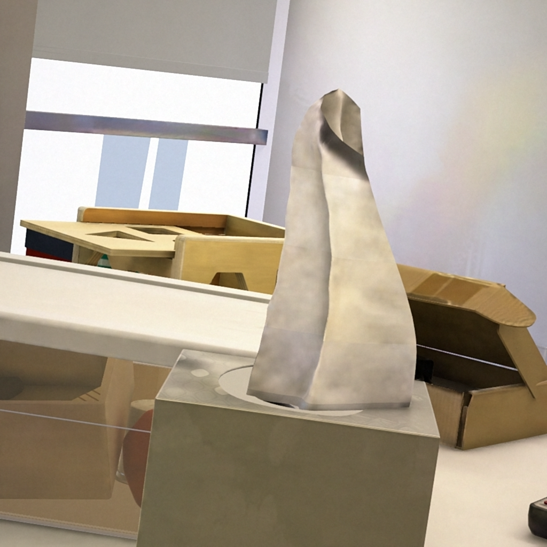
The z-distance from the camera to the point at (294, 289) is 64 cm.
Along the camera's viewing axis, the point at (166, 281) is 96 cm out.
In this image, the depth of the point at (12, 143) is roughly 262 cm.
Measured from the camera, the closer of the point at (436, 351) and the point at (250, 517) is the point at (250, 517).
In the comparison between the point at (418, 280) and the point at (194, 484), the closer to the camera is the point at (194, 484).
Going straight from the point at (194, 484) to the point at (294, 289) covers 9 cm.
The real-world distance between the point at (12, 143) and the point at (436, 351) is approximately 147 cm.
